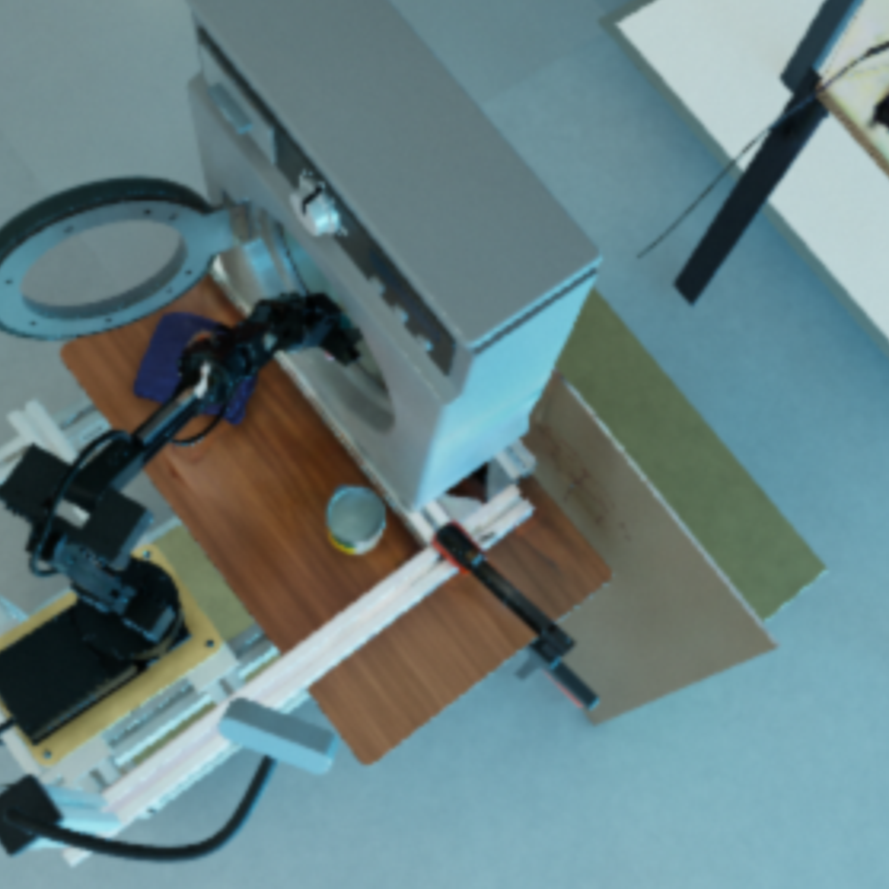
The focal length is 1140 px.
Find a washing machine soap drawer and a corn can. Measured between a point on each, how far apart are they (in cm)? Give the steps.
Washing machine soap drawer: at (250, 116), depth ≈ 96.0 cm
Corn can: at (358, 514), depth ≈ 128.0 cm
Difference in the image plane ≈ 34.1 cm
Depth difference = 128.0 - 96.0 = 32.0 cm
Total distance = sqrt(difference in the image plane^2 + depth difference^2) = sqrt(34.1^2 + 32.0^2) = 46.8 cm
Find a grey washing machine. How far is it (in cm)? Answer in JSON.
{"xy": [364, 100], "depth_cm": 92.9}
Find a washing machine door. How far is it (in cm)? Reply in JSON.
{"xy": [148, 227], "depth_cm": 111.2}
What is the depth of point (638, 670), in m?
1.64
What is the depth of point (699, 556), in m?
1.23
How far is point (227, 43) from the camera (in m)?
0.92
